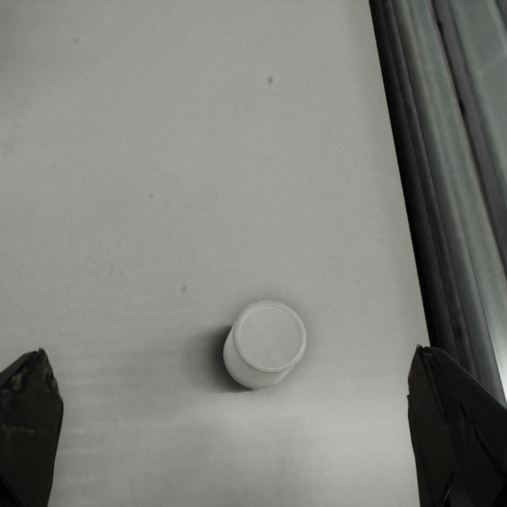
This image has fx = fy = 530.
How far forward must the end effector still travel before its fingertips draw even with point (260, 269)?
approximately 6.2 cm

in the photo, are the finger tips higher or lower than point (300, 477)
higher

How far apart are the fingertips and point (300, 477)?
approximately 5.8 cm

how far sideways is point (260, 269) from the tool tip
right: 0.6 cm

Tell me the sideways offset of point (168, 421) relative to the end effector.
left: 1.9 cm

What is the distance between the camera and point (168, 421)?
approximately 14.2 cm

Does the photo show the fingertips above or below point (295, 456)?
above

